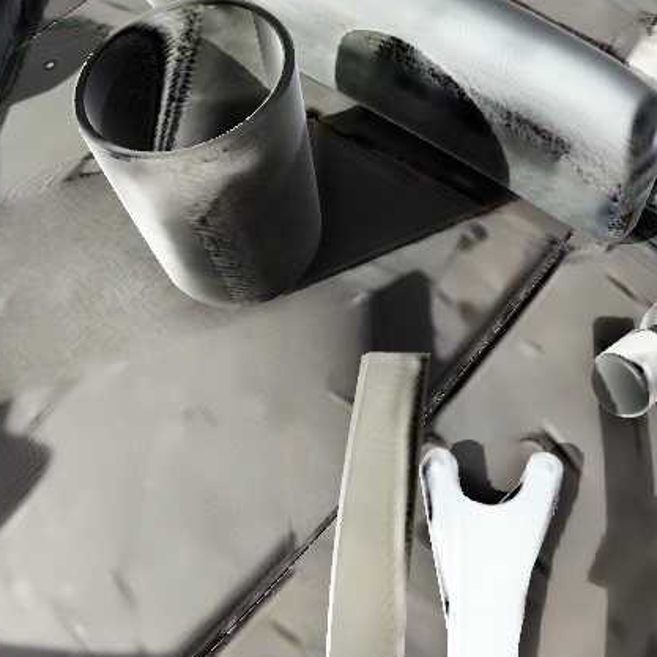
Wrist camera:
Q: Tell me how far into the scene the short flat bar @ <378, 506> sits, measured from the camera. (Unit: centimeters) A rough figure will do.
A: 12 centimetres
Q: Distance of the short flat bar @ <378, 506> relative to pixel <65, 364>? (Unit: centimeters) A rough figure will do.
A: 13 centimetres
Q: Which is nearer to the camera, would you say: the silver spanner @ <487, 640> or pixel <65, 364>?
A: the silver spanner @ <487, 640>
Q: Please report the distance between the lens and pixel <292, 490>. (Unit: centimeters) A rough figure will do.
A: 18 centimetres
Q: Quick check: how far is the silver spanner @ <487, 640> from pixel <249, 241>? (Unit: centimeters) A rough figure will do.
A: 13 centimetres
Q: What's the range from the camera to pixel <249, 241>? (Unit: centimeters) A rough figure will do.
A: 17 centimetres
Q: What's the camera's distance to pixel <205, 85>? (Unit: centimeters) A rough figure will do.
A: 19 centimetres
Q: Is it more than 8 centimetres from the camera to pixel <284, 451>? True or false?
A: true
